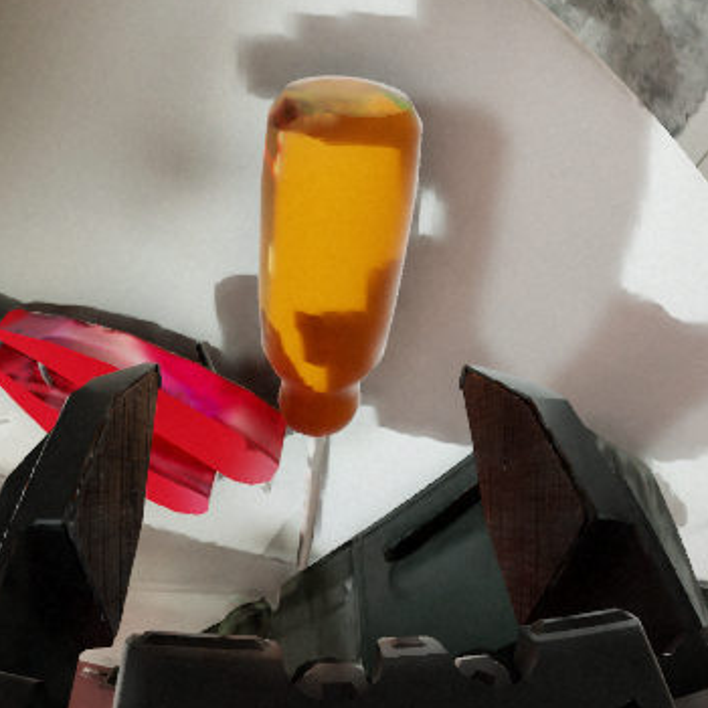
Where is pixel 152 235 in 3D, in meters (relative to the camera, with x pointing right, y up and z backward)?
(-0.046, 0.028, -0.121)

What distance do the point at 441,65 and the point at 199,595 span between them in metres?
0.26

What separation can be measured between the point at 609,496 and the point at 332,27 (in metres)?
0.09

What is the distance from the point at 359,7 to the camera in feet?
0.30

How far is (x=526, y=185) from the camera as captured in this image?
123 mm

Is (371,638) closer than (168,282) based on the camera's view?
No

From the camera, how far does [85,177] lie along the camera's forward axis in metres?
0.11

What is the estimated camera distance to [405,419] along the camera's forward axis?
6.88 inches

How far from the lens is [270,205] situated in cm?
9.5

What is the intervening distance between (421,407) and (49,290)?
113 mm

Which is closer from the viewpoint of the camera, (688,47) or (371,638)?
(371,638)

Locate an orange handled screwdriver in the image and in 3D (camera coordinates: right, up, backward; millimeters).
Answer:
(328, 162), at (-3, 30, -84)

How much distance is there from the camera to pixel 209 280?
13.2 centimetres

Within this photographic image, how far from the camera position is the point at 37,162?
104 millimetres

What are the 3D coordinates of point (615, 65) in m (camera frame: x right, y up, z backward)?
(0.512, 0.534, -0.883)

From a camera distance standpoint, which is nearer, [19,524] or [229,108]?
[19,524]

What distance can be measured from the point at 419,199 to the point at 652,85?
3.607 ft

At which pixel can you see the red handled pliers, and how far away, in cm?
(207,446), 13.9 cm

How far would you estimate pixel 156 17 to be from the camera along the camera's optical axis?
0.289ft
